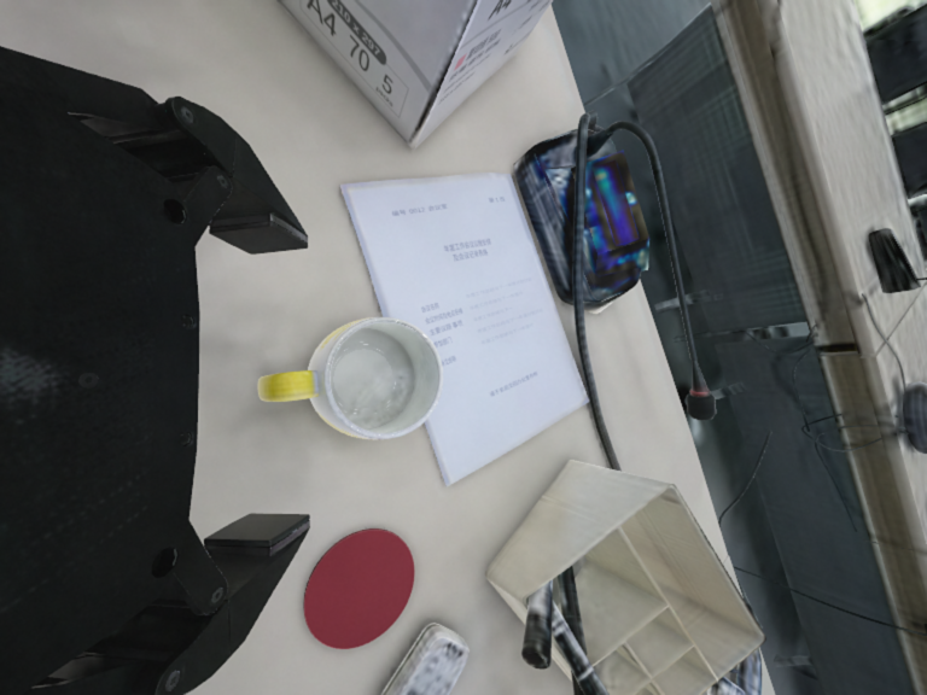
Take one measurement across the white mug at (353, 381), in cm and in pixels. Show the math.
Physical size ~ 8.3 cm
Edges: (326, 338), (389, 438)
Apparent size = sqrt((389 - 326)**2 + (438 - 338)**2) = 118 px
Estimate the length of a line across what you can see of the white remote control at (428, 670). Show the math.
Physical size ~ 4.9 cm
Edges: (405, 655), (453, 686)
Apparent size = sqrt((453 - 405)**2 + (686 - 655)**2) = 57 px
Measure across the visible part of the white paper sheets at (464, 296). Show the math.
Physical size ~ 30.1 cm
Edges: (423, 178), (516, 446)
Apparent size = sqrt((516 - 423)**2 + (446 - 178)**2) = 284 px
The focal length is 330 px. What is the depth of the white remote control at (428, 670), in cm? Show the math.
Distance = focal length * physical size / apparent size = 330 * 4.9 / 57 = 28.4 cm
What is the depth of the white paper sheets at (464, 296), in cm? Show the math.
Distance = focal length * physical size / apparent size = 330 * 30.1 / 284 = 35.0 cm
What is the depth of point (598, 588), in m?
0.36
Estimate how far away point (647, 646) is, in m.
0.34
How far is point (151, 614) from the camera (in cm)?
8.7
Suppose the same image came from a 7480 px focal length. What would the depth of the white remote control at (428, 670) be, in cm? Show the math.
Distance = focal length * physical size / apparent size = 7480 * 4.9 / 57 = 643.0 cm
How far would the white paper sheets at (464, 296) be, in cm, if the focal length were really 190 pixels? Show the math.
Distance = focal length * physical size / apparent size = 190 * 30.1 / 284 = 20.1 cm
